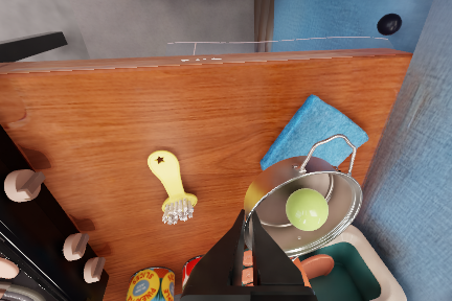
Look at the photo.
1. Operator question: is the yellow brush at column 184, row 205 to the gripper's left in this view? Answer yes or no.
yes
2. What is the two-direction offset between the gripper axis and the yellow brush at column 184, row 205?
3.0 inches to the left, 0.8 inches down
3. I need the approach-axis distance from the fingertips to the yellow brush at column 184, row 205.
2.6 inches
